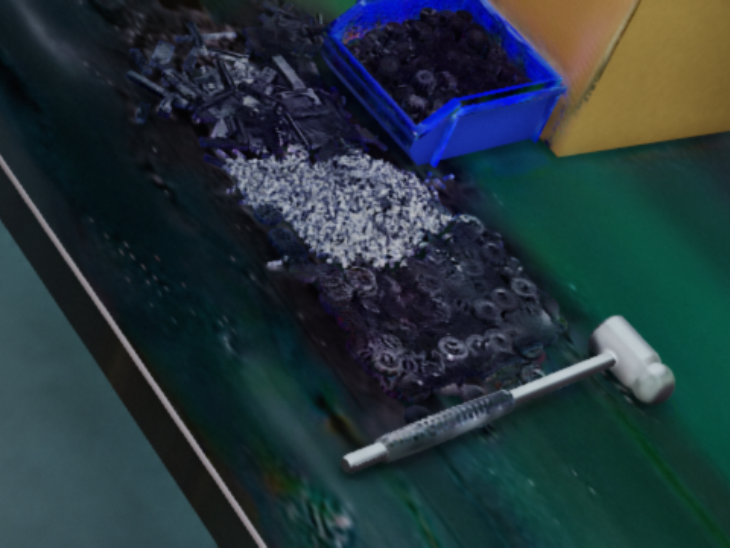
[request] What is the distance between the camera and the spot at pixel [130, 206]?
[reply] 1.34 m
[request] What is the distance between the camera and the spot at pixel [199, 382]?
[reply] 1.24 m
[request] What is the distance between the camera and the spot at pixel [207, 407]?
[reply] 1.23 m
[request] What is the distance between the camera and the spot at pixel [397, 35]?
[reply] 1.50 m
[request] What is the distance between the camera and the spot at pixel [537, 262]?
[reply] 1.44 m
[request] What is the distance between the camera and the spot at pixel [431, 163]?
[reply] 1.47 m
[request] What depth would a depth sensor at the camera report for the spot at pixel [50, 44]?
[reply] 1.43 m
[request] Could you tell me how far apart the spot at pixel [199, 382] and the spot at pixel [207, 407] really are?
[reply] 0.02 m
